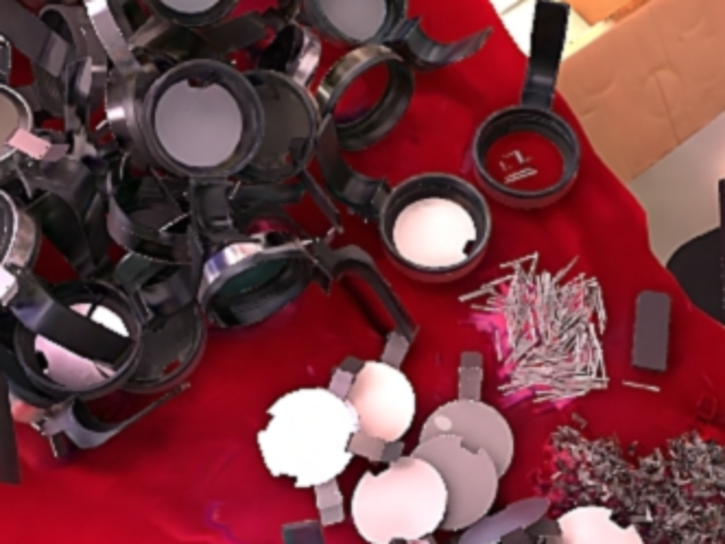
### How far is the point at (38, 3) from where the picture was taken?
0.784 m.

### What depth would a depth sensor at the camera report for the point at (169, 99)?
0.719 m.

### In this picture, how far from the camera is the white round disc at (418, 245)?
0.760 m.

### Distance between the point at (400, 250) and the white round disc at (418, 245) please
0.012 m.

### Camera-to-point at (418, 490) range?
0.674 m.

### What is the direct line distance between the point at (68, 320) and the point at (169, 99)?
0.149 m.

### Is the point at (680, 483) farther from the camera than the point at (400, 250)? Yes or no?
No.

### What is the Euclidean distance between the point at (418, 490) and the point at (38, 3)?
0.408 m.

